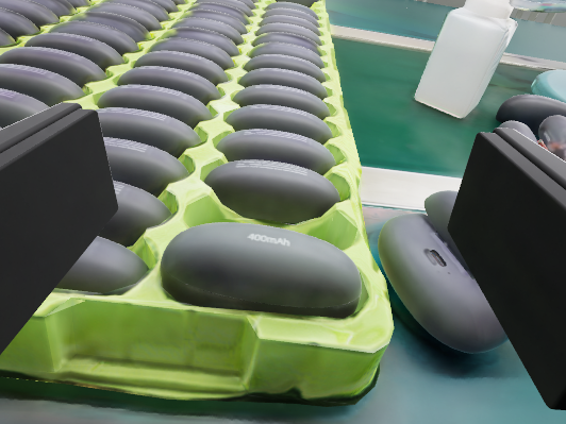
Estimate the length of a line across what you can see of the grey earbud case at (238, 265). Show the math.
Physical size ≈ 6.5 cm
Edges: (160, 259), (360, 276)
Size in pixels = √((360 − 160)² + (276 − 259)²) = 201 px
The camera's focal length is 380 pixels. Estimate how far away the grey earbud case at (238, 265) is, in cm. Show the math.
Depth = focal length × physical size ÷ size in pixels = 380 × 6.5 ÷ 201 = 12.3 cm
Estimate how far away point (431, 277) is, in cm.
15.1
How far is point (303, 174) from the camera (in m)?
0.178
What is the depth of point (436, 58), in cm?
33.6
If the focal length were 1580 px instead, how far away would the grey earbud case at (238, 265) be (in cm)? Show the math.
Depth = focal length × physical size ÷ size in pixels = 1580 × 6.5 ÷ 201 = 51.1 cm
